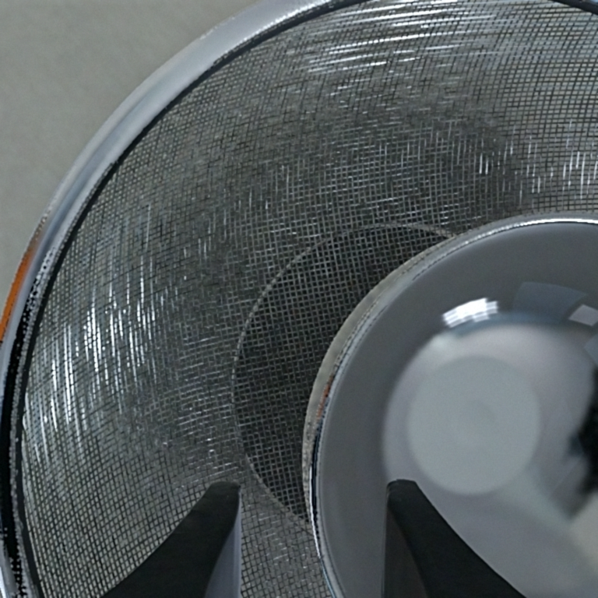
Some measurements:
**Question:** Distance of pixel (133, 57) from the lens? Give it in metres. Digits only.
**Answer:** 0.199

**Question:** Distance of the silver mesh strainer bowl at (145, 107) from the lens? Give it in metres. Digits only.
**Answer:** 0.119

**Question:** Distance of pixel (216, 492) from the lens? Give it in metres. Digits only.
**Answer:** 0.111

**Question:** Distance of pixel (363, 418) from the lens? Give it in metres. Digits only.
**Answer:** 0.189

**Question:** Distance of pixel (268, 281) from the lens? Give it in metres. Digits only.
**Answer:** 0.207

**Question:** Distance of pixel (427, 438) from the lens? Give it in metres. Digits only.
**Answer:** 0.201

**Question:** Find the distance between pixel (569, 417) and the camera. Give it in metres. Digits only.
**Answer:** 0.205

